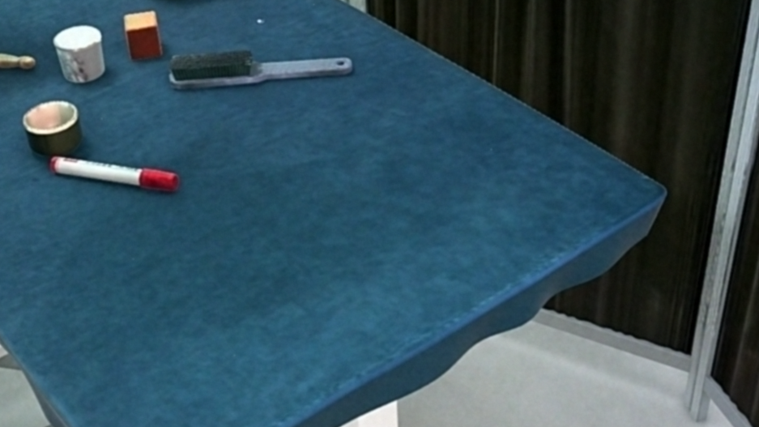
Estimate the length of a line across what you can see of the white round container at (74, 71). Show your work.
Real span ~ 4.9 cm
Edges: (61, 66), (103, 60)
Span in the image = sqrt((103 - 61)**2 + (66 - 60)**2) = 42 px
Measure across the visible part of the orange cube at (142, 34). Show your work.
Real span ~ 5.5 cm
Edges: (139, 13), (146, 58)
Span in the image = sqrt((146 - 139)**2 + (58 - 13)**2) = 46 px
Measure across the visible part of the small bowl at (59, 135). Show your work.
Real span ~ 5.9 cm
Edges: (26, 136), (80, 123)
Span in the image = sqrt((80 - 26)**2 + (136 - 123)**2) = 56 px
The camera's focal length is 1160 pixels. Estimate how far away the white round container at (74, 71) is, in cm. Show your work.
Distance = focal length * real span / span in the image = 1160 * 4.9 / 42 = 135.3 cm
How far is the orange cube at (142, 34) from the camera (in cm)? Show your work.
Distance = focal length * real span / span in the image = 1160 * 5.5 / 46 = 138.7 cm
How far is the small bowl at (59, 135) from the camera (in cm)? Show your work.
Distance = focal length * real span / span in the image = 1160 * 5.9 / 56 = 122.2 cm
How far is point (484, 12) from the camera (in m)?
1.656
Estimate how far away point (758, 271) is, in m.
1.561
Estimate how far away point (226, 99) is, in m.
1.306
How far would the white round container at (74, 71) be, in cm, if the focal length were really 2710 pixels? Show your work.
Distance = focal length * real span / span in the image = 2710 * 4.9 / 42 = 316.2 cm
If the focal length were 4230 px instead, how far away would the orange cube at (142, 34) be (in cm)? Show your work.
Distance = focal length * real span / span in the image = 4230 * 5.5 / 46 = 505.8 cm
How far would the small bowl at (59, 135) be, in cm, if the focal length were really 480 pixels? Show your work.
Distance = focal length * real span / span in the image = 480 * 5.9 / 56 = 50.6 cm
